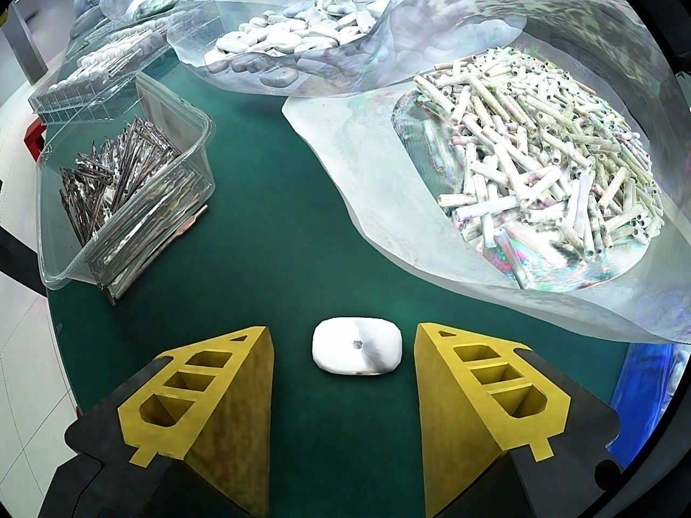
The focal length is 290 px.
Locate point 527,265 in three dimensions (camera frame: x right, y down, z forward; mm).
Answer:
(83, 3, 116)

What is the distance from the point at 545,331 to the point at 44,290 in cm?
62.3

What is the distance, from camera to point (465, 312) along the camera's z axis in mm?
120

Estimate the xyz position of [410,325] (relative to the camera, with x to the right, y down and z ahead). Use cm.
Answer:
(2.7, 2.8, 11.9)

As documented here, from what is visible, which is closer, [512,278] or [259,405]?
[259,405]

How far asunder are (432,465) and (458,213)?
9.2 cm

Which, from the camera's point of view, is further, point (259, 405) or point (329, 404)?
point (329, 404)

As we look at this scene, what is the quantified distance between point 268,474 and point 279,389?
40mm

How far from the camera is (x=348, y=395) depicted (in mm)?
107

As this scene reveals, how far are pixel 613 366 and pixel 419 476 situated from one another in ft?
0.391

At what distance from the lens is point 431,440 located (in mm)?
67

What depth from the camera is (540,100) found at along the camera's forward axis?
0.136 metres

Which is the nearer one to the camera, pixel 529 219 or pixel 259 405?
pixel 259 405

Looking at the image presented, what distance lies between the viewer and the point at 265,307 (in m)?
0.123

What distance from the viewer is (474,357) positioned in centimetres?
7.3

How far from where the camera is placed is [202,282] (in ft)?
0.423

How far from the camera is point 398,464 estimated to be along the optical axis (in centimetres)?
9.3
